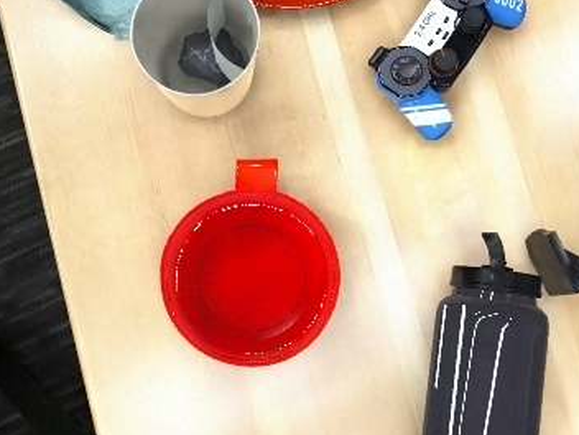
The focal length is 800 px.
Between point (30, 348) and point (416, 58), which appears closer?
point (416, 58)

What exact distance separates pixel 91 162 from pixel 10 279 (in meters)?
1.048

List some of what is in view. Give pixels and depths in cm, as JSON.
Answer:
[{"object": "small black block", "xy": [568, 267], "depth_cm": 64.0}, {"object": "dark water bottle", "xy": [509, 371], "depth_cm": 60.8}, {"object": "red container", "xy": [239, 292], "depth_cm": 65.9}, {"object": "thin curved grey sheet", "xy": [213, 22], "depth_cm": 63.8}]

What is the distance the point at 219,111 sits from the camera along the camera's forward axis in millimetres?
685

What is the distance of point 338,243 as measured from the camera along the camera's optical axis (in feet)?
2.312

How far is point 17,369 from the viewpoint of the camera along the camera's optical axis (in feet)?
5.137

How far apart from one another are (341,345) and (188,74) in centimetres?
26.8

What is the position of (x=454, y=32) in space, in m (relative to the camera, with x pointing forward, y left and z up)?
(0.683, -0.143, 0.160)

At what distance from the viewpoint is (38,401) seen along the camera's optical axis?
156.3 cm

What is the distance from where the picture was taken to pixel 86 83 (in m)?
0.710

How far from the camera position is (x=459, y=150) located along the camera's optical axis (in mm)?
714

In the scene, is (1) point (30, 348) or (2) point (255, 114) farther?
(1) point (30, 348)

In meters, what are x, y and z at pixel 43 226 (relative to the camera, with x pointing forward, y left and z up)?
(1.668, 0.507, -0.018)

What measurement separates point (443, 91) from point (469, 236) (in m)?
0.130

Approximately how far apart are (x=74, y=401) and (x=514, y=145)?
1.209 m

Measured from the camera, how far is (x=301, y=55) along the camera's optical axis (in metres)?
0.717

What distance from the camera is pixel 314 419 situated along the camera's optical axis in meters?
0.692
